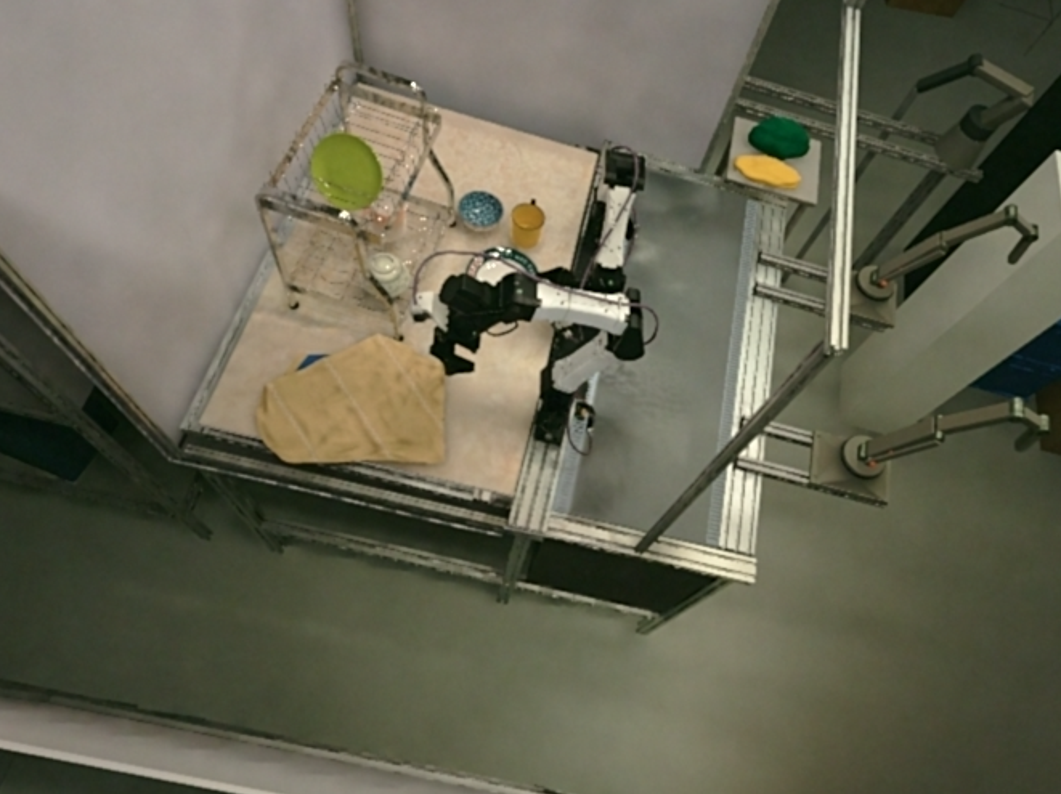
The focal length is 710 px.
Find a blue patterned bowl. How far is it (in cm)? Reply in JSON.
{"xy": [479, 214], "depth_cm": 193.1}
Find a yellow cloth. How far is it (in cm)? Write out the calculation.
Pixel: (313, 416)
Edge pixels: (260, 396), (444, 399)
Apparent span = sqrt((444 - 260)^2 + (399 - 396)^2) = 184 px
True span: about 40.7 cm
Distance from the camera = focal length * true span / apparent span = 710 * 40.7 / 184 = 157.0 cm
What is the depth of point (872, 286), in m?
1.949
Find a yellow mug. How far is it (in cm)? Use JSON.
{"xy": [520, 220], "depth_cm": 193.0}
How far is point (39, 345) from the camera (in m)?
1.372
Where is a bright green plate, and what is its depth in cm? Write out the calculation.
Pixel: (353, 154)
Edge pixels: (316, 186), (377, 156)
Apparent span = sqrt((377 - 316)^2 + (186 - 156)^2) = 68 px
True span: about 14.9 cm
Distance from the camera = focal length * true span / apparent span = 710 * 14.9 / 68 = 155.6 cm
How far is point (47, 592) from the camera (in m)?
2.213
